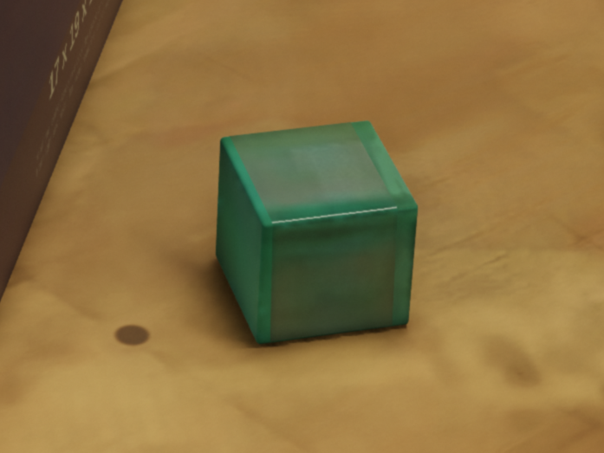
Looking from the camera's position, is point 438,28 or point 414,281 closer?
point 414,281

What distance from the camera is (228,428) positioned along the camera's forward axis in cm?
64.3

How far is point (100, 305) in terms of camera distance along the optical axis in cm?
67.5

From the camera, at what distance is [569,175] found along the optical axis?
0.724 metres

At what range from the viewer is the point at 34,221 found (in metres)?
0.699

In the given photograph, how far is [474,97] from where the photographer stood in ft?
2.458

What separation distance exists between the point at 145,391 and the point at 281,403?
1.06 inches

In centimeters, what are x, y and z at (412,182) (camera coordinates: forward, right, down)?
(71.9, 2.4, -1.0)

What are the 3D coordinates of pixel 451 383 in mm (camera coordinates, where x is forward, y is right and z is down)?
(659, 30, 31)

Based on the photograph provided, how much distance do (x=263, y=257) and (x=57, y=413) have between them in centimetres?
5.1

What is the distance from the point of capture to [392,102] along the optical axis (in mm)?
745

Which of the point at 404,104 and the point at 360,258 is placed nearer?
the point at 360,258

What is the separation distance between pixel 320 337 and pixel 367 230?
2.7 cm

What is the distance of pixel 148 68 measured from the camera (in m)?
0.752

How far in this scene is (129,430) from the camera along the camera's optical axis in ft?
2.103

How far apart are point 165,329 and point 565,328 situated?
82 mm
